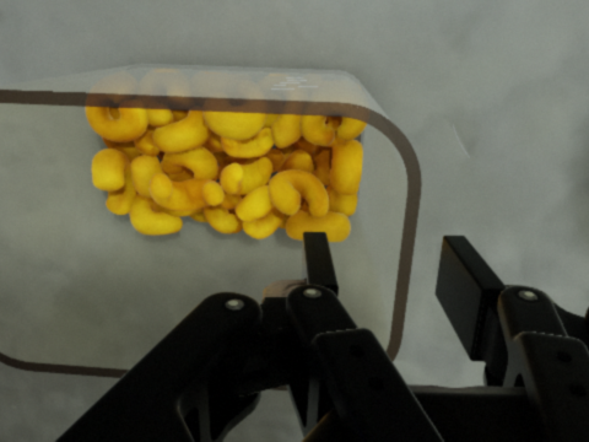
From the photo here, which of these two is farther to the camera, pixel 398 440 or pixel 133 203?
pixel 133 203

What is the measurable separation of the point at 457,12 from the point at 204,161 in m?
0.155

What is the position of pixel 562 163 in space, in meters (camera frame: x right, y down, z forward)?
(0.154, -0.033, 0.302)

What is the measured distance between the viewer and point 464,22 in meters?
0.278

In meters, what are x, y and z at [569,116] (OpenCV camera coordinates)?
(0.153, -0.058, 0.292)

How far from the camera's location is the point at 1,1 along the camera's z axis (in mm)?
288

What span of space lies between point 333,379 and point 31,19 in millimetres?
291

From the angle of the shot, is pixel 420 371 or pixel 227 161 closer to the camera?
pixel 227 161

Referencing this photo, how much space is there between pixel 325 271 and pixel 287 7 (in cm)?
19.1

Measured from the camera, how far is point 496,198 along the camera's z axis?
312 millimetres

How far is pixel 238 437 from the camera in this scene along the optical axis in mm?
395

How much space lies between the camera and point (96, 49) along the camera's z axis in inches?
11.60

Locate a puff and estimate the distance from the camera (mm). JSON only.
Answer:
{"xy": [169, 138], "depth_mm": 261}

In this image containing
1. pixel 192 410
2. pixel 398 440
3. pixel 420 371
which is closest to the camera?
pixel 398 440

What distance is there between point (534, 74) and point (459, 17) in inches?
2.04

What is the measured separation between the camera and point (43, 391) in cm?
39.1

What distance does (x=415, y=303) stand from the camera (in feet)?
1.123

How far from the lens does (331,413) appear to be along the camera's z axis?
0.300 feet
